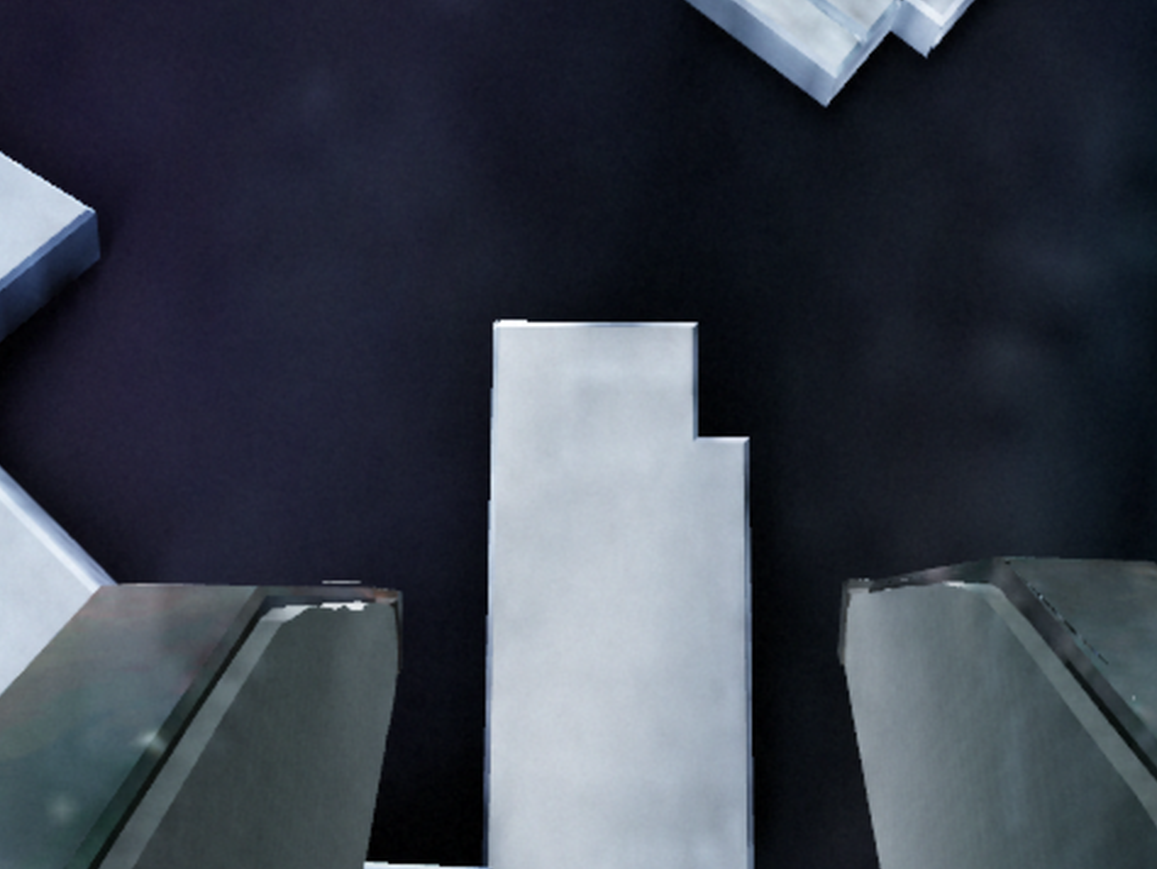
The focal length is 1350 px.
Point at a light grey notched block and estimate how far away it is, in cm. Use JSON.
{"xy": [635, 684], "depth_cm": 9.5}
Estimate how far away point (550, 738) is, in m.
0.09
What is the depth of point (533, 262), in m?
0.11
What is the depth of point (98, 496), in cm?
10.3
